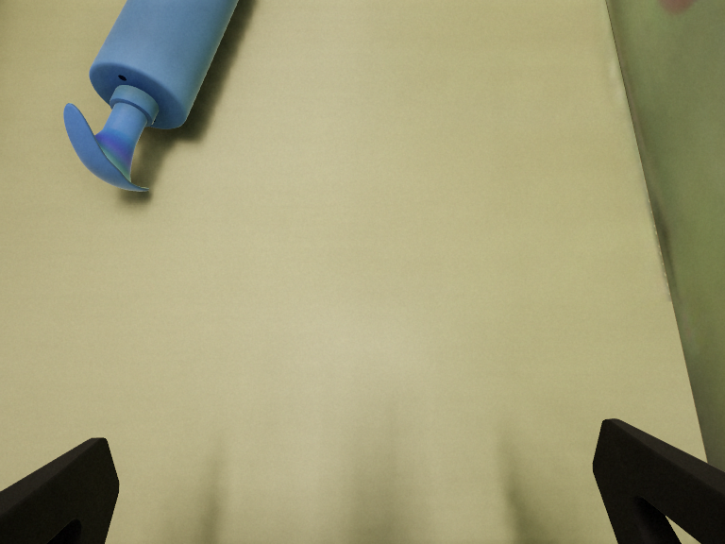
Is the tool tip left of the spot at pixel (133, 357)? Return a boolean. false
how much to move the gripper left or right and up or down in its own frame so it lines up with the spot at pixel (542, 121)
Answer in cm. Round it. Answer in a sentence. The alignment correction needed for the spot at pixel (542, 121) in the gripper's frame is 9cm right and 4cm up.
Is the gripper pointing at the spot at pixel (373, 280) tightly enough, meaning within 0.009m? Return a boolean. false
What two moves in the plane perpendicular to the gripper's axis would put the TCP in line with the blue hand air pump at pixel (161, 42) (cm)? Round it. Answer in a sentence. To line the gripper up with the blue hand air pump at pixel (161, 42) in its own frame, it should move 7cm left and 7cm up.
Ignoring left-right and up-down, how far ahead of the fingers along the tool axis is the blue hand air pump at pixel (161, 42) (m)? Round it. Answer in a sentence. Along the tool axis, the blue hand air pump at pixel (161, 42) sits beyond the tool tip by 0.15m.
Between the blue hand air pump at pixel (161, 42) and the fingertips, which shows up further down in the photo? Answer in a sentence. In the photo, the fingertips appear further down.
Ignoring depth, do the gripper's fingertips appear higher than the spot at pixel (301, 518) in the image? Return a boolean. True.
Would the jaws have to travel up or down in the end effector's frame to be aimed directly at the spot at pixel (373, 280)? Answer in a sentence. To aim directly at the spot at pixel (373, 280), the end effector must shift, in its own frame, down.
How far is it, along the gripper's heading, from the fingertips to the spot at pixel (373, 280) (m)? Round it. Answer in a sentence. The forward offset of the spot at pixel (373, 280) from the gripper's fingertips along the gripper's axis is 0.12m.
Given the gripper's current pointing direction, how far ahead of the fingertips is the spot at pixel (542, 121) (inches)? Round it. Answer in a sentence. The remaining forward travel before the fingers are even with the spot at pixel (542, 121) is 7in.
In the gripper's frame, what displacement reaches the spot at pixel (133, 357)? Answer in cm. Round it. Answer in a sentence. The hand-frame displacement from the fingertips to the spot at pixel (133, 357) is 9cm left, 4cm down and 10cm forward.
